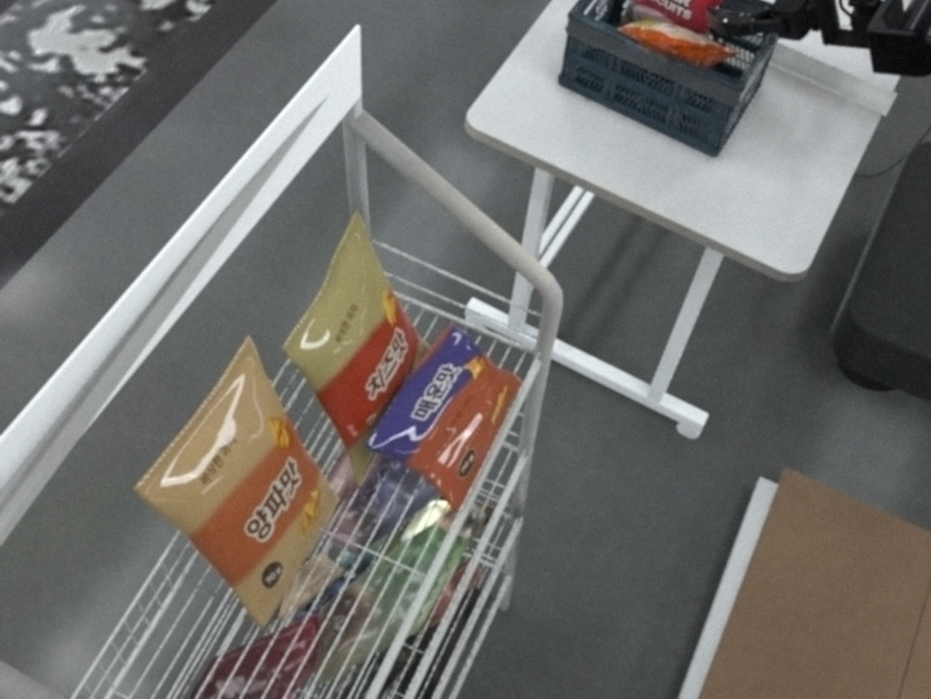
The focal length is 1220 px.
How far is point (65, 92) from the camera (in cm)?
290.3
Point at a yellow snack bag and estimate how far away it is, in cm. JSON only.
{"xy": [351, 371], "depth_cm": 137.6}
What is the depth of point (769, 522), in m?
2.369
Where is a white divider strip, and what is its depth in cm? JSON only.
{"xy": [822, 69], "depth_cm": 208.7}
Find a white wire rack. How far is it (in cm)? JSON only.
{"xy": [100, 376], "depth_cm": 101.0}
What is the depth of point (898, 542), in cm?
237.3
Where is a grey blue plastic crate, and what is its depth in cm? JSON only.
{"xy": [628, 90], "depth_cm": 205.1}
